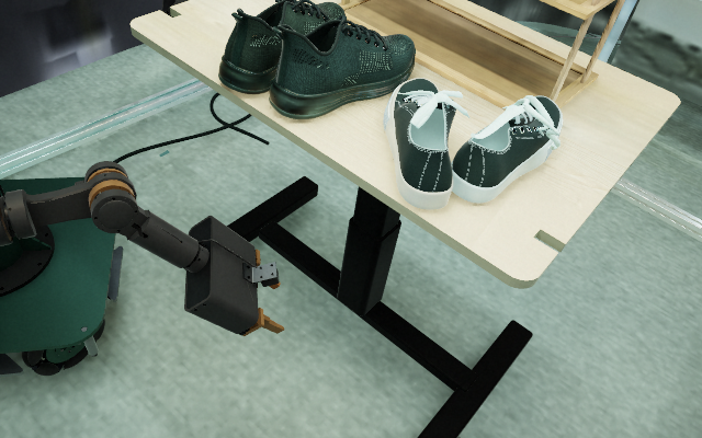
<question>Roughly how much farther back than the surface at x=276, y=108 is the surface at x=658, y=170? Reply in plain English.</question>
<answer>The depth of the surface at x=658, y=170 exceeds that of the surface at x=276, y=108 by 1.4 metres.</answer>
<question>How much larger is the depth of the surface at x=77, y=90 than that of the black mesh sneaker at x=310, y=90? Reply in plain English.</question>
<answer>Taking the black mesh sneaker at x=310, y=90 as the reference, the surface at x=77, y=90 is farther away by 1.3 metres.</answer>
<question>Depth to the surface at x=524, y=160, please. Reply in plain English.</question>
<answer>The distance between the lens and the surface at x=524, y=160 is 0.7 metres.</answer>
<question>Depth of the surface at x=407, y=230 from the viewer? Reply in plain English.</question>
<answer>From the lens, the surface at x=407, y=230 is about 1.8 metres away.</answer>
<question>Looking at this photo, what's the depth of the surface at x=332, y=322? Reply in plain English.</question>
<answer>Looking through the camera, the surface at x=332, y=322 is about 1.5 metres away.</answer>
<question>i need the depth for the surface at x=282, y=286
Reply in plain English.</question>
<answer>Judging by eye, the surface at x=282, y=286 is 1.6 metres from the camera.</answer>
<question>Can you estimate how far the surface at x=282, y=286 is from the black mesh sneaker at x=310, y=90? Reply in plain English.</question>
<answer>Straight-line distance, the black mesh sneaker at x=310, y=90 to the surface at x=282, y=286: 0.9 metres.</answer>
